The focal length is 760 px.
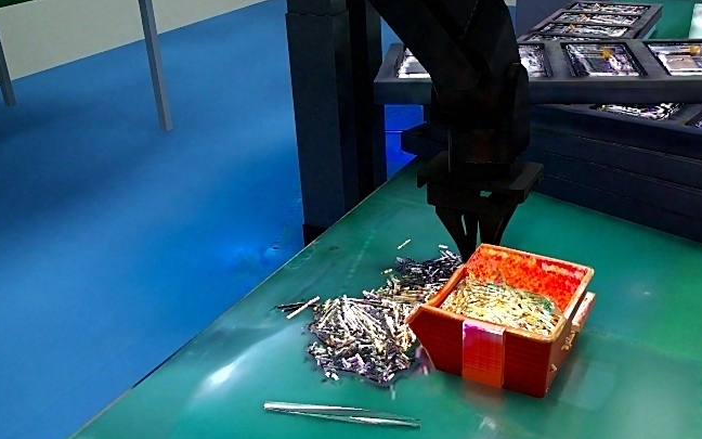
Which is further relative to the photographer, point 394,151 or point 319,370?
point 394,151

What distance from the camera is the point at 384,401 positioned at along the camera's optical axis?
60.3 centimetres

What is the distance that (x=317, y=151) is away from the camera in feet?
3.682

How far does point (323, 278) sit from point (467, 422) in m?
0.253

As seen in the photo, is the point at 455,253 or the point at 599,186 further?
the point at 599,186

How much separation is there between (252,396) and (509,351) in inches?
8.17

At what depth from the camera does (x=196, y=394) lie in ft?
2.053

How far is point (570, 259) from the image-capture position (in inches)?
30.87

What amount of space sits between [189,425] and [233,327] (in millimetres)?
131

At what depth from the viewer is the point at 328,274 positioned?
0.786 m

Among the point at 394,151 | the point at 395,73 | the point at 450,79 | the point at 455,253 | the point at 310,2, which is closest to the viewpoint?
the point at 450,79

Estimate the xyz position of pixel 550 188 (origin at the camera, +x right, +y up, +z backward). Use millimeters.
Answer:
(242, 38, -916)

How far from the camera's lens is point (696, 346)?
0.641 meters

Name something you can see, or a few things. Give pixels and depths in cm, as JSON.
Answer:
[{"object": "orange container", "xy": [503, 345], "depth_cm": 57.2}, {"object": "dark rectangular holder", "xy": [693, 143], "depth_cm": 77.8}, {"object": "tray", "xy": [593, 197], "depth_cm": 87.6}]

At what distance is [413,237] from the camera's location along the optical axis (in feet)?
2.780

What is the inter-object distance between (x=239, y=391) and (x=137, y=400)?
8.3 centimetres

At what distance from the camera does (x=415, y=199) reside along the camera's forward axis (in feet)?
3.073

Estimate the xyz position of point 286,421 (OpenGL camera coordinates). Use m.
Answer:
(-0.049, -0.155, -0.590)
